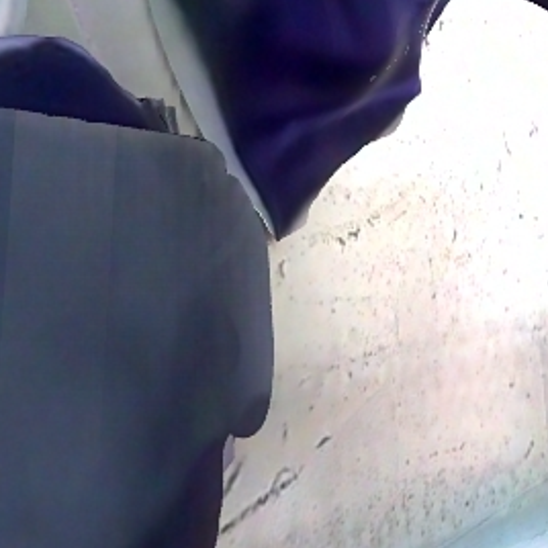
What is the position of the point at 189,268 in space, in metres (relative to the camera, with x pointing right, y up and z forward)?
(-0.032, 0.002, 0.474)

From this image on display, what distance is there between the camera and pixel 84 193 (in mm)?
429

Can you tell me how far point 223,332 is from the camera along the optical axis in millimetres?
491

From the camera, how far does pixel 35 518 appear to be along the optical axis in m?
0.42

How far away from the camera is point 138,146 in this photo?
1.478 ft

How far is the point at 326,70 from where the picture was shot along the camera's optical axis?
22.91 inches

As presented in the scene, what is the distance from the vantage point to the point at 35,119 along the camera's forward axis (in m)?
0.41

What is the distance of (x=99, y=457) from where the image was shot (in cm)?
43.9

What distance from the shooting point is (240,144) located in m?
0.57

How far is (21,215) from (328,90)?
227mm

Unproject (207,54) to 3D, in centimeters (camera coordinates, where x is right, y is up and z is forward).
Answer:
(-2.9, 9.7, 54.7)

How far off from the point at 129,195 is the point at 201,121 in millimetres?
112

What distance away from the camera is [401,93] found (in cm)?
67.4

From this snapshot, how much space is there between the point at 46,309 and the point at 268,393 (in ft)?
0.42

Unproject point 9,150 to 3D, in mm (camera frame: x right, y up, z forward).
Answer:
(-86, 40, 400)
